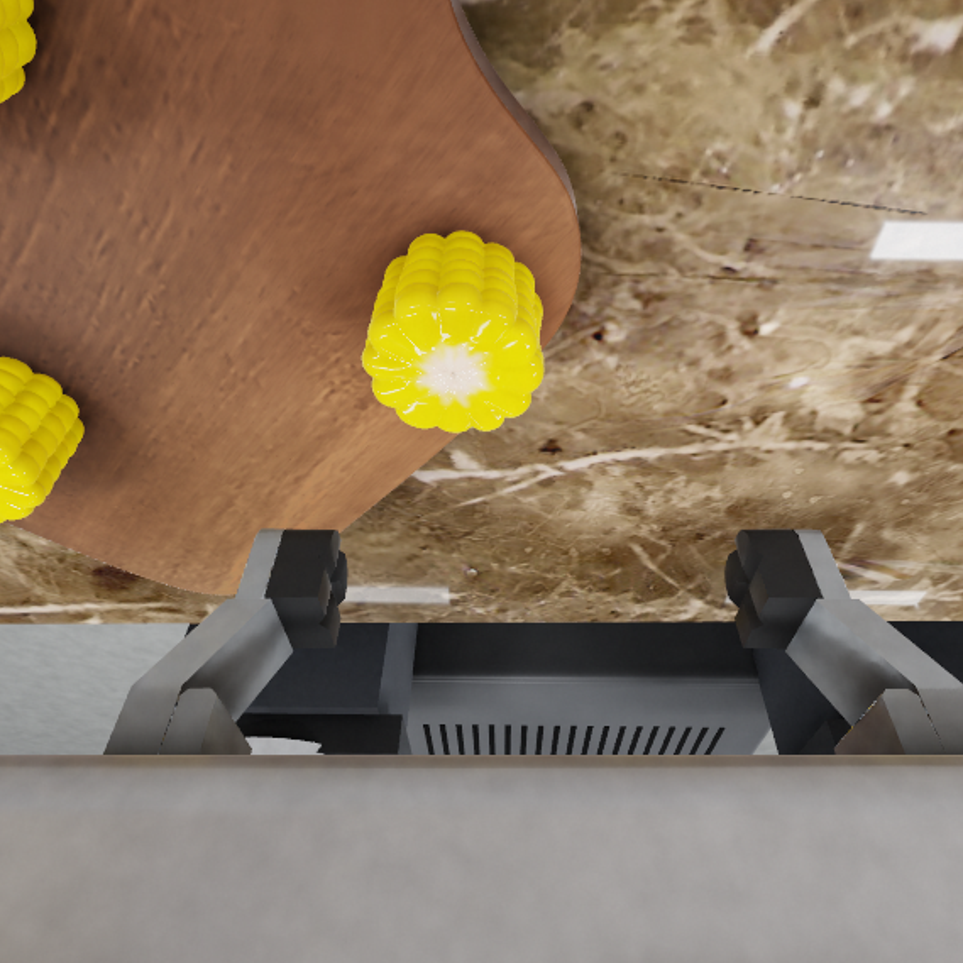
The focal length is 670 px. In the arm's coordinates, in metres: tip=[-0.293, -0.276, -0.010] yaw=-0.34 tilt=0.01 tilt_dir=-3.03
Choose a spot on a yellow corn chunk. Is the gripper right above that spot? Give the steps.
Yellow corn chunk: at (474, 342)
Going straight down, the gripper lands at: (532, 390)
Gap right in the image ≈ -0.015 m
Gap up in the image ≈ 0.015 m
Image right, in the arm's axes = (cos(yaw), sin(yaw)) = (cos(-0.34), sin(-0.34)) = (0.943, -0.333)
Image up, in the arm's axes = (-sin(yaw), cos(yaw)) = (0.333, 0.943)
Move = gap right × image right + gap up × image up = -0.015 × (0.943, -0.333) + 0.015 × (0.333, 0.943) = (-0.009, 0.019) m
New position = tip + move = (-0.293, -0.276) + (-0.009, 0.019) = (-0.302, -0.257) m
Length of the move = √((-0.009)² + 0.019²) = 0.021 m
Lined up (within 0.02 m)? 0.021 ≥ 0.02, so no
